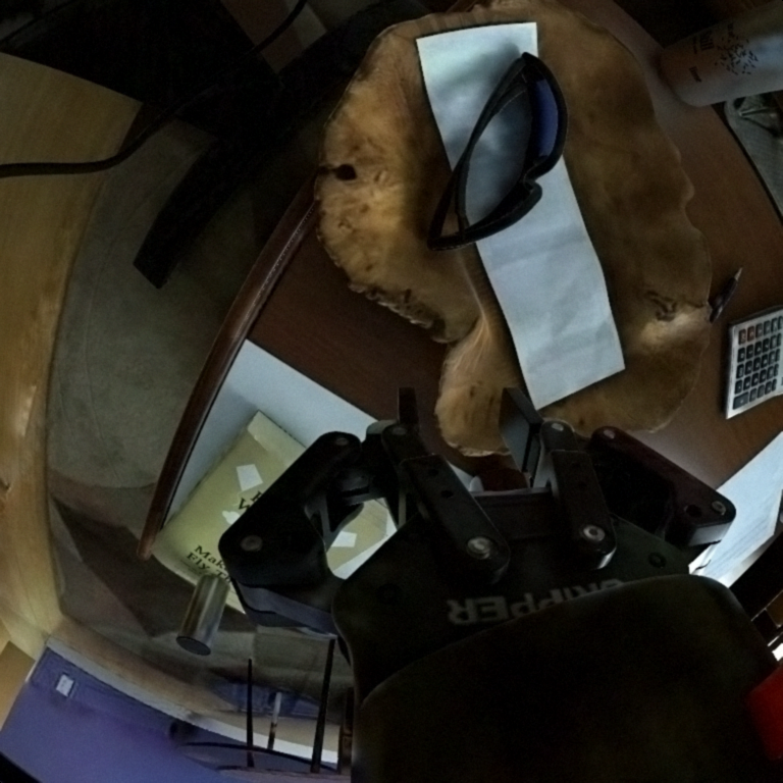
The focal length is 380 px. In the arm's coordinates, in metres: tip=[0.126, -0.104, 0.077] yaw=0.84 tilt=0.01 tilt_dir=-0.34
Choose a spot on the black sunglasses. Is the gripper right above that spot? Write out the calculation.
Black sunglasses: pixel (543, 86)
Going straight down, the gripper lands at: (431, 341)
Error right in the image: about 0.060 m
Error up in the image: about 0.172 m
Image right, in the arm's axes = (cos(yaw), sin(yaw)) = (cos(0.84), sin(0.84)) = (0.667, 0.745)
Image up, in the arm's axes = (-sin(yaw), cos(yaw)) = (-0.745, 0.667)
Move = error right * image right + error up * image up = 0.060 * (0.667, 0.745) + 0.172 * (-0.745, 0.667) = (-0.088, 0.159) m
Target = tip + move = (0.126, -0.104) + (-0.088, 0.159) = (0.038, 0.055) m
Length of the move = sqrt((-0.088)^2 + 0.159^2) = 0.182 m
Lined up (within 0.02 m)? 0.182 >= 0.02, so no
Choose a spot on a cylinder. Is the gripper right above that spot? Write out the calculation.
Cylinder: pixel (211, 606)
Going straight down, the gripper lands at: (431, 341)
Error right in the image: about -0.193 m
Error up in the image: about -0.220 m
Image right, in the arm's axes = (cos(yaw), sin(yaw)) = (cos(0.84), sin(0.84)) = (0.667, 0.745)
Image up, in the arm's axes = (-sin(yaw), cos(yaw)) = (-0.745, 0.667)
Move = error right * image right + error up * image up = -0.193 * (0.667, 0.745) + (-0.220) * (-0.745, 0.667) = (0.035, -0.291) m
Target = tip + move = (0.126, -0.104) + (0.035, -0.291) = (0.161, -0.395) m
Length of the move = sqrt(0.035^2 + (-0.291)^2) = 0.293 m
Lined up (within 0.02 m)? 0.293 >= 0.02, so no
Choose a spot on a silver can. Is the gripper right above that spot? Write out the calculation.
Silver can: pixel (679, 69)
Going straight down, the gripper lands at: (431, 341)
Error right in the image: about 0.182 m
Error up in the image: about 0.229 m
Image right, in the arm's axes = (cos(yaw), sin(yaw)) = (cos(0.84), sin(0.84)) = (0.667, 0.745)
Image up, in the arm's axes = (-sin(yaw), cos(yaw)) = (-0.745, 0.667)
Move = error right * image right + error up * image up = 0.182 * (0.667, 0.745) + 0.229 * (-0.745, 0.667) = (-0.049, 0.288) m
Target = tip + move = (0.126, -0.104) + (-0.049, 0.288) = (0.077, 0.184) m
Length of the move = sqrt((-0.049)^2 + 0.288^2) = 0.292 m
Lined up (within 0.02 m)? 0.292 >= 0.02, so no
